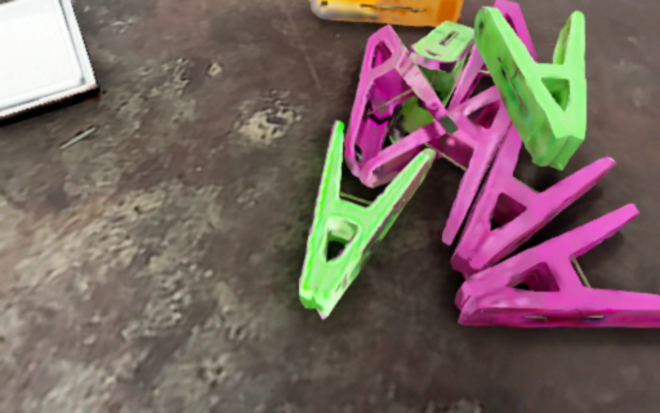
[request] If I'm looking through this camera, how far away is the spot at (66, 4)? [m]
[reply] 0.171 metres
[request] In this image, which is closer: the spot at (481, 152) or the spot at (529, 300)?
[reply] the spot at (529, 300)
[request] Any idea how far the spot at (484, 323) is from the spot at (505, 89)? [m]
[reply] 0.068 metres
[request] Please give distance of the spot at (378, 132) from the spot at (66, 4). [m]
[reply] 0.127 metres
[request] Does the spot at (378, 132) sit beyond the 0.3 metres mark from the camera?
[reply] nope
